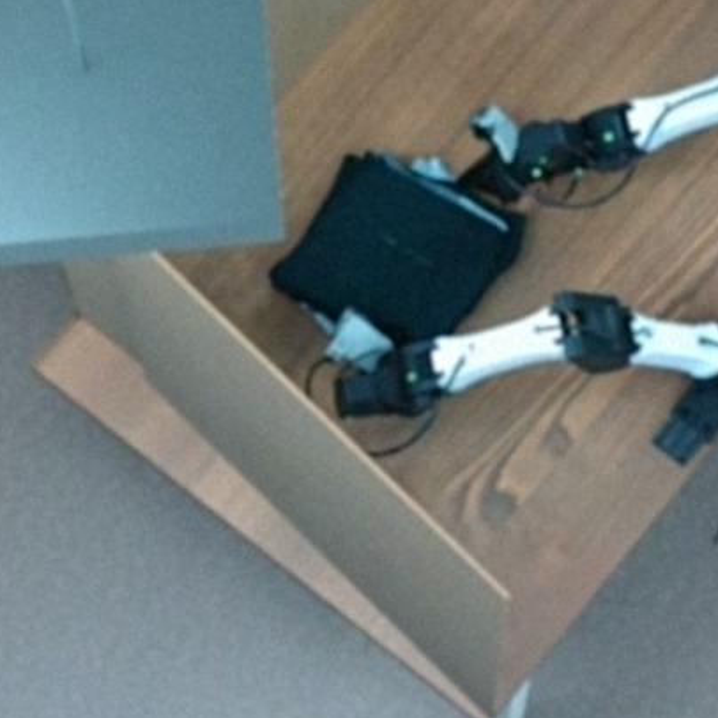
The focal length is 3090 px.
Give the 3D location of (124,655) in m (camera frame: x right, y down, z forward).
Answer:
(-0.384, 0.485, 5.084)

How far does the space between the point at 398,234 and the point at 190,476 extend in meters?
0.458

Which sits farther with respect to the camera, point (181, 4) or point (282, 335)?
point (282, 335)

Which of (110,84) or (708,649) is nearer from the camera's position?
(110,84)

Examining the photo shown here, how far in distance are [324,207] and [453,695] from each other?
0.732m

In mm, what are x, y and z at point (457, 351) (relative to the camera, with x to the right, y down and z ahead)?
(130, -11, 4107)

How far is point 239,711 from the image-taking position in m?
5.053

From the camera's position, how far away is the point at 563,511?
438.2 centimetres

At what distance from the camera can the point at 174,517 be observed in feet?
16.903

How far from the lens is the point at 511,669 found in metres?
4.315

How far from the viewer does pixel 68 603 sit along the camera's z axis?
5111mm

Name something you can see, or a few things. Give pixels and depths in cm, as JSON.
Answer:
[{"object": "folded black clothes", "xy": [379, 237], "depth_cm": 443.8}]

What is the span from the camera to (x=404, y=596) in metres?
4.100

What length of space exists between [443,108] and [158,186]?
2.202 m

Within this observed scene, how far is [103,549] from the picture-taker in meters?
5.138

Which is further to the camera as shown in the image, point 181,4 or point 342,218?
point 342,218

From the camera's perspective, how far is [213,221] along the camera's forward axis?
238.7 cm

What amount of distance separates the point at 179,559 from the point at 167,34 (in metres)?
2.762
